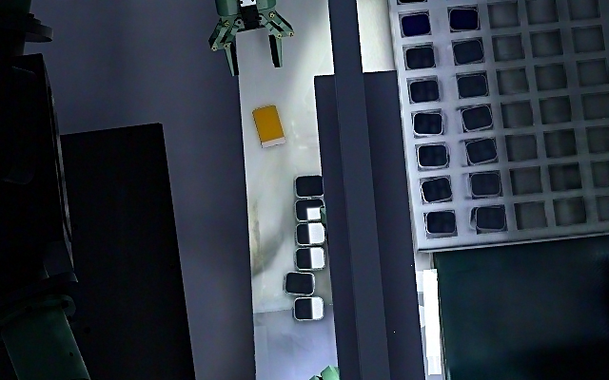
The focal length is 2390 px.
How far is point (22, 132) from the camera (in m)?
3.151
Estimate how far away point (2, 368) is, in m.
4.183
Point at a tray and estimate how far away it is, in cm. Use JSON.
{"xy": [520, 45], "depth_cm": 387.8}
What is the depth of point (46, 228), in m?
3.296
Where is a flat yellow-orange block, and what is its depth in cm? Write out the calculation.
Location: (272, 129)
Opposite edges: (263, 107), (274, 145)
Span in pixels = sqrt((274 - 263)^2 + (145 - 107)^2) = 40 px
Actual span: about 6.6 cm
Depth = focal length * actual span / span in pixels = 2390 * 6.6 / 40 = 394.4 cm
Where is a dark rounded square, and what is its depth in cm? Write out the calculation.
Location: (459, 20)
Opposite edges: (449, 19), (478, 19)
Span in pixels = 478 - 449 = 29 px
Actual span: about 4.8 cm
Depth = focal length * actual span / span in pixels = 2390 * 4.8 / 29 = 395.6 cm
